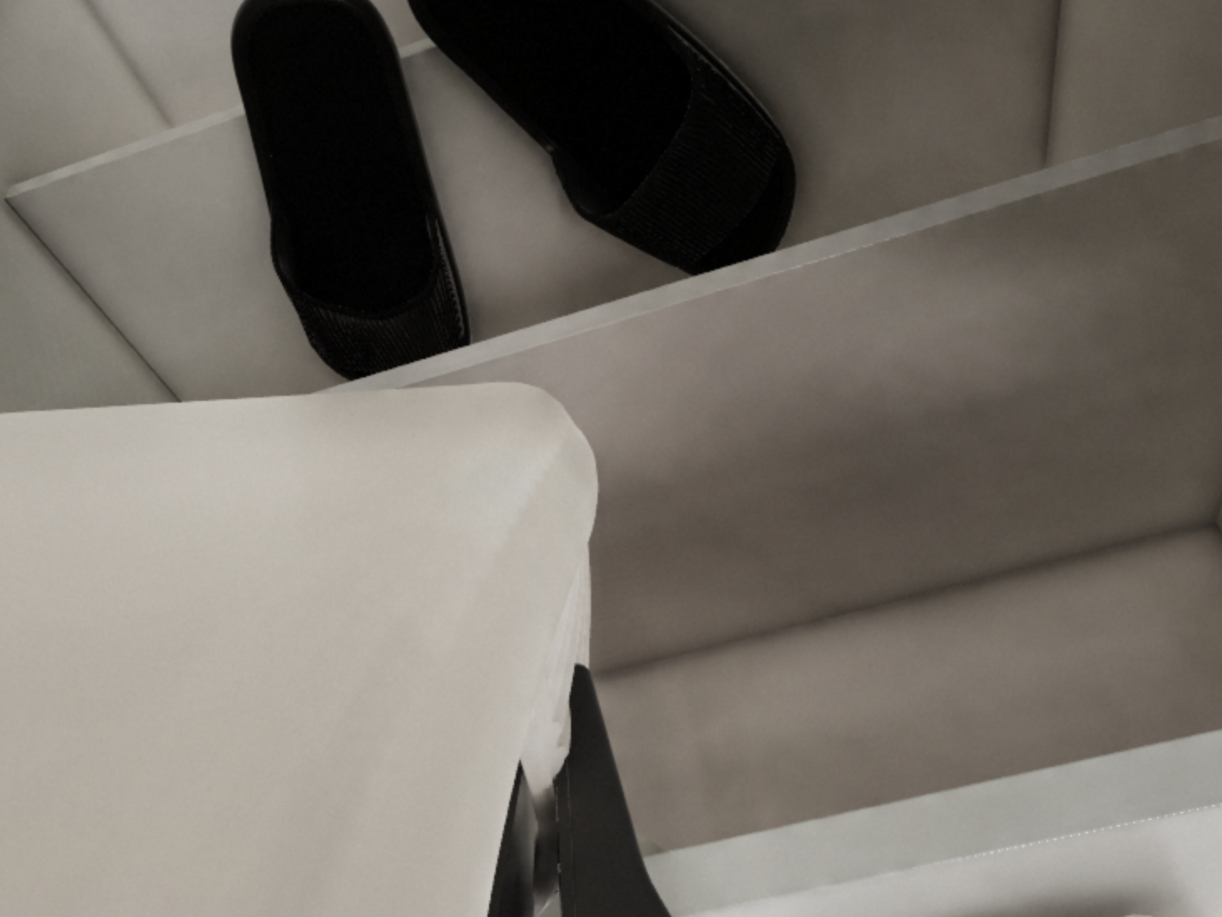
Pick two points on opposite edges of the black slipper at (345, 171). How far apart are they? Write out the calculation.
True span ≈ 9.1 cm
Opposite edges: (265, 194), (425, 150)
Span in pixels = sqrt((425 - 265)^2 + (194 - 150)^2) = 166 px
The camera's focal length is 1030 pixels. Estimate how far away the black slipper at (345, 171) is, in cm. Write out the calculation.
Depth = focal length * true span / span in pixels = 1030 * 9.1 / 166 = 56.5 cm
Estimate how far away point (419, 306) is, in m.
0.573
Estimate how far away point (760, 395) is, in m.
0.407
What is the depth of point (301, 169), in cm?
55.4
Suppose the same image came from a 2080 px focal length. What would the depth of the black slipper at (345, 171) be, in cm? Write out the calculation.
Depth = focal length * true span / span in pixels = 2080 * 9.1 / 166 = 114.0 cm
